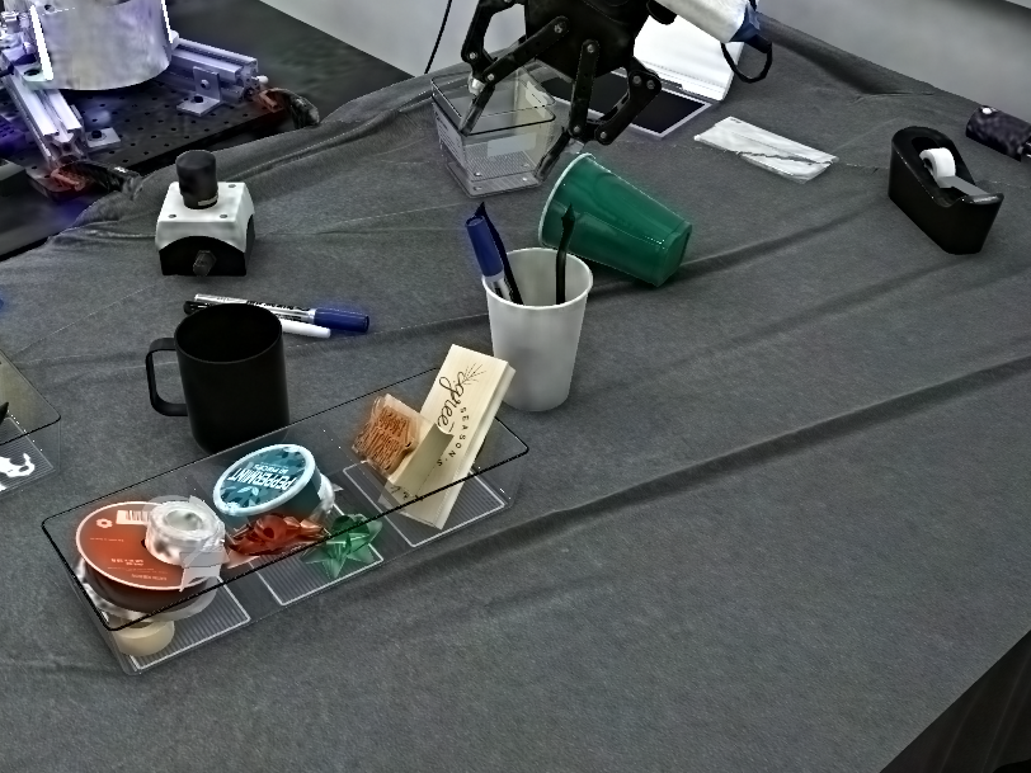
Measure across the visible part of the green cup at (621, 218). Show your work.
Real size ≈ 13.5 cm
Opposite edges: (549, 195), (688, 241)
Apparent size = √((688 - 549)² + (241 - 195)²) = 146 px
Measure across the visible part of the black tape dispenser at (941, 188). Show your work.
Real size ≈ 7.3 cm
Opposite edges: (911, 219), (965, 165)
Apparent size = √((965 - 911)² + (219 - 165)²) = 76 px
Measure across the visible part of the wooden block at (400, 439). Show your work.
Real size ≈ 5.1 cm
Opposite edges: (379, 472), (418, 412)
Apparent size = √((418 - 379)² + (472 - 412)²) = 72 px
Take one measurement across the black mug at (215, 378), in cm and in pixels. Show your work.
Real size ≈ 11.3 cm
Opposite edges: (148, 387), (285, 369)
Apparent size = √((285 - 148)² + (387 - 369)²) = 138 px
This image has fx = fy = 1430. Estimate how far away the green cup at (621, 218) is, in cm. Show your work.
Depth = focal length · real size / apparent size = 1430 · 13.5 / 146 = 132.2 cm
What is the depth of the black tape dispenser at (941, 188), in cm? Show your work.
Depth = focal length · real size / apparent size = 1430 · 7.3 / 76 = 137.4 cm
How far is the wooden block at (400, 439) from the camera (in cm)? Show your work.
Depth = focal length · real size / apparent size = 1430 · 5.1 / 72 = 101.3 cm
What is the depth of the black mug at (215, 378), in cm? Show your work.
Depth = focal length · real size / apparent size = 1430 · 11.3 / 138 = 117.1 cm
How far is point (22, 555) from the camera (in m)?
1.04
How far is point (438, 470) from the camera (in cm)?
106.1
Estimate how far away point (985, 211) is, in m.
1.34
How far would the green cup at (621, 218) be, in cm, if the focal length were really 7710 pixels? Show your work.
Depth = focal length · real size / apparent size = 7710 · 13.5 / 146 = 712.9 cm
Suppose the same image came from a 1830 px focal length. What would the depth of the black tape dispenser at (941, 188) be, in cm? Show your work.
Depth = focal length · real size / apparent size = 1830 · 7.3 / 76 = 175.8 cm
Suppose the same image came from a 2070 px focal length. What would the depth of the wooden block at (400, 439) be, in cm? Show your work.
Depth = focal length · real size / apparent size = 2070 · 5.1 / 72 = 146.6 cm
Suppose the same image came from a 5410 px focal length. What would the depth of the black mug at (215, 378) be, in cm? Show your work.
Depth = focal length · real size / apparent size = 5410 · 11.3 / 138 = 443.0 cm
